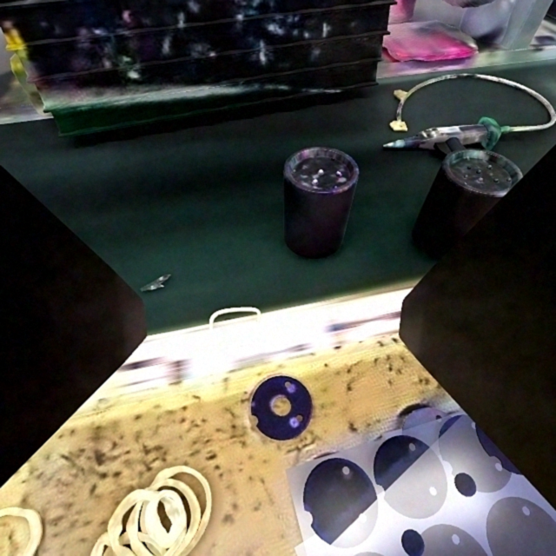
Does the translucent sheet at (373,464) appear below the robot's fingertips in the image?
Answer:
yep
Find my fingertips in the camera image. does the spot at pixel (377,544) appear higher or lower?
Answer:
lower
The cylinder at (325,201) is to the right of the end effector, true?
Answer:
yep
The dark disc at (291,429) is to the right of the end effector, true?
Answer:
yep
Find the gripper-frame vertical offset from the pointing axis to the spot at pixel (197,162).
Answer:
up: 71 mm
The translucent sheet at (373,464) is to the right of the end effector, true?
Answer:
yep
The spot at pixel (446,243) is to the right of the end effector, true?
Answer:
yep
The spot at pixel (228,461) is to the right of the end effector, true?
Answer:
nope
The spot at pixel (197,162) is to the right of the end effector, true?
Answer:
nope
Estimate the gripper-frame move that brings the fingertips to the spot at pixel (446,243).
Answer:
right: 182 mm, then down: 23 mm, then forward: 257 mm
